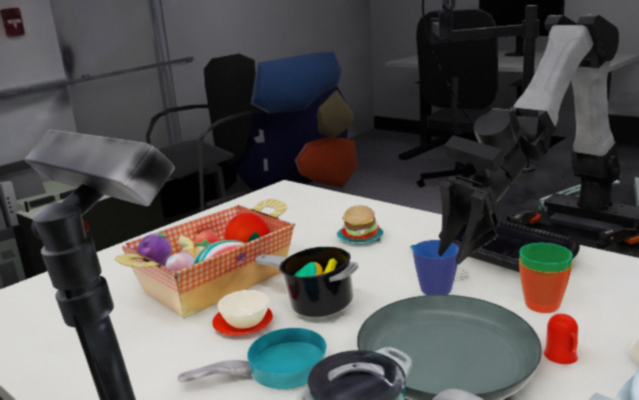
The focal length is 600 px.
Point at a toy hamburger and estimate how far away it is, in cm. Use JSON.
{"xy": [358, 222], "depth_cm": 123.1}
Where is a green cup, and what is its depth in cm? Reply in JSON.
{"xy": [561, 256], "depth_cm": 95.9}
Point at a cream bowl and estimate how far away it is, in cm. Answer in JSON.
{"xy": [233, 304], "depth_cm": 99.6}
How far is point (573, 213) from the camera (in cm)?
131.5
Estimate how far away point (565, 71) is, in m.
1.04
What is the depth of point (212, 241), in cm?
113.4
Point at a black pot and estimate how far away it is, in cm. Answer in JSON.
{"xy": [321, 302], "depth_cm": 95.0}
